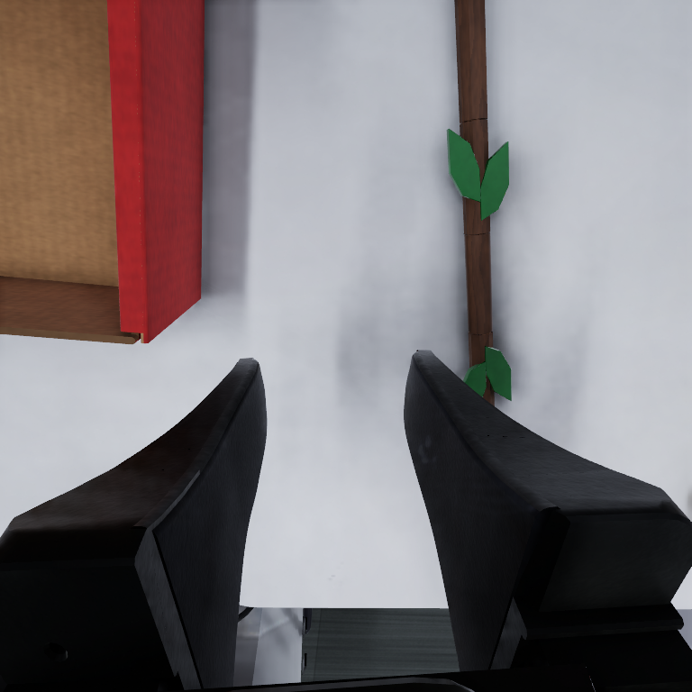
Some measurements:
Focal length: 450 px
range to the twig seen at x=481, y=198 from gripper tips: 127 millimeters.
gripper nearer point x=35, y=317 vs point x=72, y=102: Point x=35, y=317.
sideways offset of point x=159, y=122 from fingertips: 53 millimeters to the left.
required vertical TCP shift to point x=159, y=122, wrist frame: 61 millimeters up.
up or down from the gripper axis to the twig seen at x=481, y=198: Up.
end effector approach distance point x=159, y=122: 58 millimeters.
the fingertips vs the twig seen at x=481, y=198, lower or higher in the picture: Lower.
